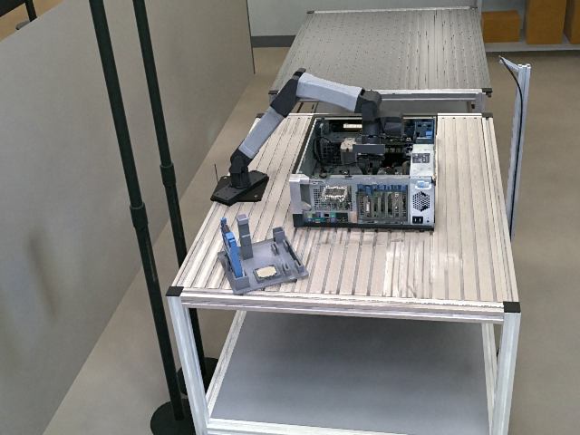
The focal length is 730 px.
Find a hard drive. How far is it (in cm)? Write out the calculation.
Position in the image: (227, 239)
Endpoints: (224, 217), (239, 277)
Size in the image = sqrt((239 - 224)^2 + (277 - 217)^2) = 62 px
Real size ≈ 16.7 cm
Depth = focal length * real size / size in the image = 730 * 16.7 / 62 = 196.6 cm
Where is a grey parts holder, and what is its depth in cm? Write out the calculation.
Position in the image: (262, 256)
Endpoints: (241, 214), (272, 285)
Size in the image = sqrt((272 - 241)^2 + (285 - 214)^2) = 77 px
Real size ≈ 21.2 cm
Depth = focal length * real size / size in the image = 730 * 21.2 / 77 = 201.0 cm
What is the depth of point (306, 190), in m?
2.144
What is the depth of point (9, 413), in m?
2.251
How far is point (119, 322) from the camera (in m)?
2.930
